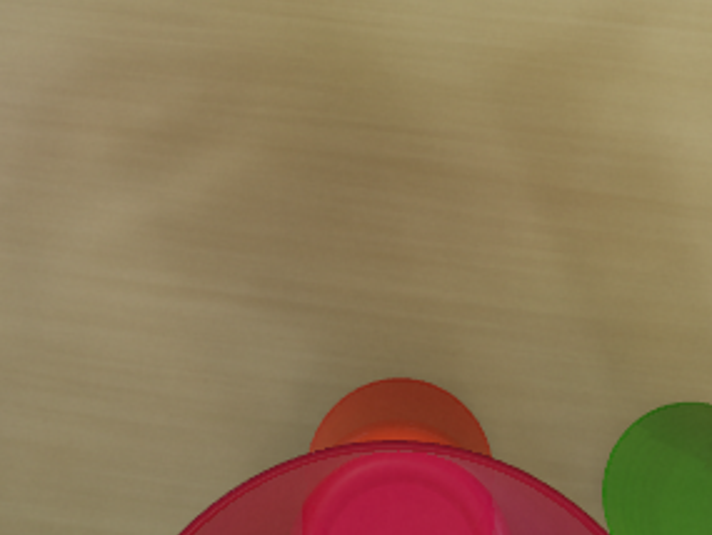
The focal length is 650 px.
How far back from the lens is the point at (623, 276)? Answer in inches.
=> It's about 10.7 in away.
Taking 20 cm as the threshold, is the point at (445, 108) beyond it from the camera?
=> Yes.
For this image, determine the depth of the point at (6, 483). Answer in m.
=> Its depth is about 0.278 m.
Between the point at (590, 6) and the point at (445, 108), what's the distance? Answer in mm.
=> ~83 mm
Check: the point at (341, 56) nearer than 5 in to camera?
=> No.
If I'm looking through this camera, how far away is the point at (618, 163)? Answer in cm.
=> The depth is 27.9 cm.
